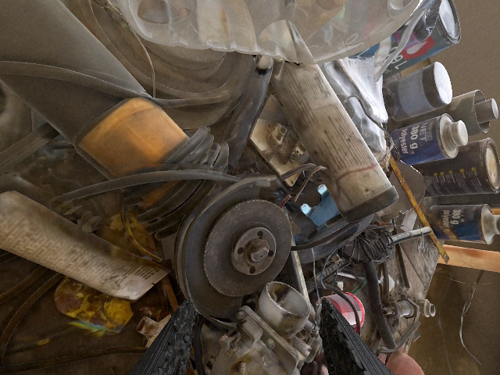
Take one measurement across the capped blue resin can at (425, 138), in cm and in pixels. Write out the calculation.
Actual size ~ 7.9 cm
Endpoints: (420, 122), (432, 160)
Size in the image = sqrt((432 - 420)**2 + (160 - 122)**2) = 40 px
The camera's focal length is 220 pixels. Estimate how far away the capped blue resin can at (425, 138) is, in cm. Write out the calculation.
Depth = focal length * actual size / size in the image = 220 * 7.9 / 40 = 43.5 cm
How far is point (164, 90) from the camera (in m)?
0.201
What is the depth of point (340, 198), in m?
0.215
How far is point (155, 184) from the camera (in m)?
0.153
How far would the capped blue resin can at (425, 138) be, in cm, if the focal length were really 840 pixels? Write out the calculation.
Depth = focal length * actual size / size in the image = 840 * 7.9 / 40 = 165.9 cm
